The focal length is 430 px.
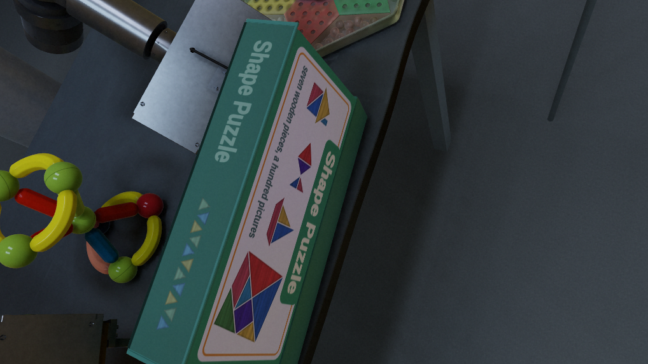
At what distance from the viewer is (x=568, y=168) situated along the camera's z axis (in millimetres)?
1141

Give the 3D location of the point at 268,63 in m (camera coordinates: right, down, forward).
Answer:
(-0.048, -0.104, 0.379)

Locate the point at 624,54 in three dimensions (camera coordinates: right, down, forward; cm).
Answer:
(83.9, -35.6, 118.9)

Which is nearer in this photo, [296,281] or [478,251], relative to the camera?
[296,281]

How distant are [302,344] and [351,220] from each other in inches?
5.94

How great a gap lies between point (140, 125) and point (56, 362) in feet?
1.21

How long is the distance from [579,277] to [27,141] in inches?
51.26

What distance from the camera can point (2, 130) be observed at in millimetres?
872

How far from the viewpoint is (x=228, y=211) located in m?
0.35

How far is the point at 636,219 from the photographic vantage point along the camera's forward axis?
1051 millimetres

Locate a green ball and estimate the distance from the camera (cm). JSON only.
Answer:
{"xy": [20, 255], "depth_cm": 43.0}

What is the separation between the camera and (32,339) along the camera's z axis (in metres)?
0.39

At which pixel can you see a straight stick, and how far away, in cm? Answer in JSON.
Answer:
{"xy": [102, 251], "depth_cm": 53.9}

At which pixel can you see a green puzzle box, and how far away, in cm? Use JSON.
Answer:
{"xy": [266, 196], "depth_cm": 37.6}

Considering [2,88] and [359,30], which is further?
[2,88]

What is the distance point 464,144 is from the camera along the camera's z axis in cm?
125.5

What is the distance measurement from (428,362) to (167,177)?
0.84 meters

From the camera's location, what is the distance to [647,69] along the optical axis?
115.7 centimetres

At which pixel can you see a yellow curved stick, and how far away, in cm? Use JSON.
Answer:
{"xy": [67, 214], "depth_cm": 44.0}

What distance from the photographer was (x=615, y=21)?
1227mm

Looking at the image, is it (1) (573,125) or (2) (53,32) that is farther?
(1) (573,125)
